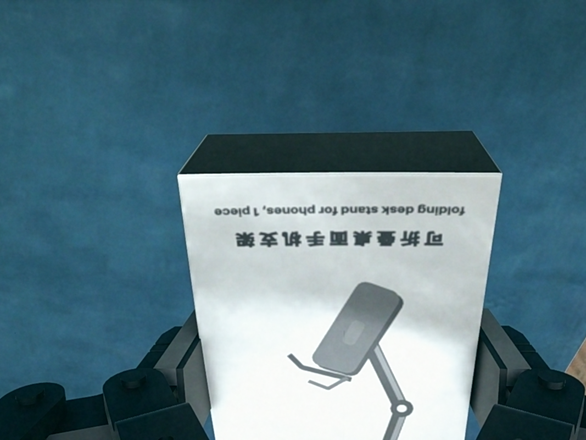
**Let me know the depth of the white product box near <292, 271>.**
Approximately 122 mm

**Need depth of the spot at <274, 360> from the camera.**
Approximately 133 mm

**What's the depth to the spot at <389, 379>?**
Approximately 133 mm

**In this image, which is closer: the spot at <562, 407> or the spot at <239, 306>?**
The spot at <562, 407>

**Need depth of the spot at <520, 344> from the camera.**
Approximately 131 mm

**How far away from the viewer does the spot at <352, 383> sit?**
Approximately 135 mm

**Report the depth value at the spot at <344, 214>.**
Approximately 115 mm

